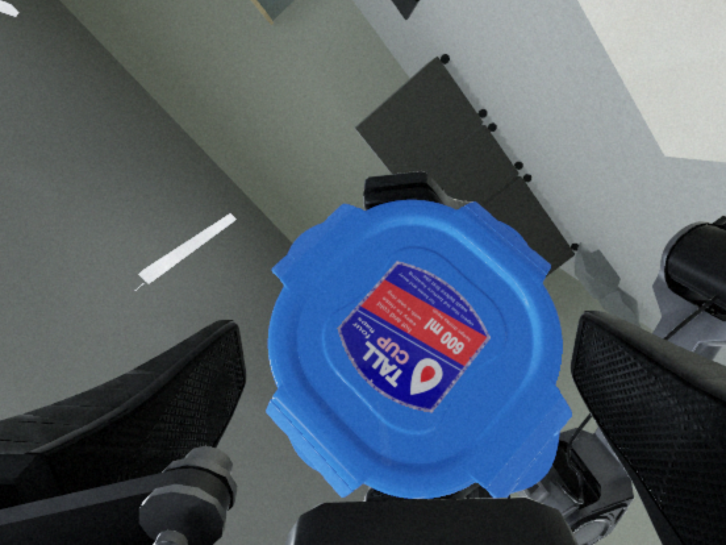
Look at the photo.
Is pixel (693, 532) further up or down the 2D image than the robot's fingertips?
down

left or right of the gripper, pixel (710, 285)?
right

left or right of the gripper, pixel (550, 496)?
right

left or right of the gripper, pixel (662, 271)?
right

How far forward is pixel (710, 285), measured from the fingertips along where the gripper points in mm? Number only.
224

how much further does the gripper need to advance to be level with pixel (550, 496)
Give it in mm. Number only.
195

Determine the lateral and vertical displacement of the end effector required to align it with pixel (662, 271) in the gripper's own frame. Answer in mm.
261 right / 93 down

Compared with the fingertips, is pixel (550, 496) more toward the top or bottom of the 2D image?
bottom

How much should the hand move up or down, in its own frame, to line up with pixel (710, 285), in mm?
85 down

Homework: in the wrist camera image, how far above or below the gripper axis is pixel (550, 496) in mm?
304 down

